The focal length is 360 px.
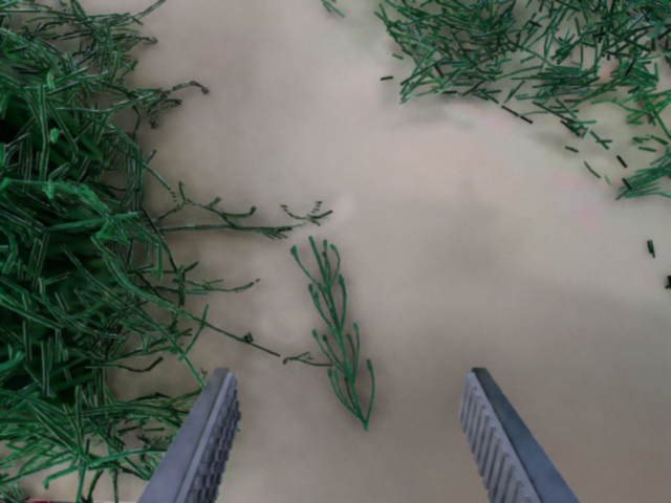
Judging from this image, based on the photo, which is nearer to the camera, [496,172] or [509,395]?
[509,395]

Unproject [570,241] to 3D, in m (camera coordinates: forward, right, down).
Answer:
(0.238, 0.155, -0.007)

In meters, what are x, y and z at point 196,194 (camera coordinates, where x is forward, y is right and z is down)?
(0.228, -0.087, -0.036)

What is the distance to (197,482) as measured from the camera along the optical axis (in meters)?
0.093

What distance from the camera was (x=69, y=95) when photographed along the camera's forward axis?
0.575 feet

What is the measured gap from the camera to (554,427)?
218 mm

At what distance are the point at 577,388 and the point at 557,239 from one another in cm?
9.3

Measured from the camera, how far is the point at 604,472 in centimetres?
21.6

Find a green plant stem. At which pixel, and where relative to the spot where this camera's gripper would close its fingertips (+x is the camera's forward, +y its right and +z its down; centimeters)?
(327, 289), offset (6.6, -1.0, -2.6)

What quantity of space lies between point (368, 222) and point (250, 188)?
0.078m

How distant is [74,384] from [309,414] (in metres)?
0.130

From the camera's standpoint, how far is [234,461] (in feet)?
0.670

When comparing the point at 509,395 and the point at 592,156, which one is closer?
the point at 509,395

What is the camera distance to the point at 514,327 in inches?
8.93

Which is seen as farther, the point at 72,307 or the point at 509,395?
the point at 509,395

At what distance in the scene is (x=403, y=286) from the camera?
8.92 inches

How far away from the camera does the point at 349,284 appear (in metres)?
0.225

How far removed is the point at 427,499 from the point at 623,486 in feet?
0.388
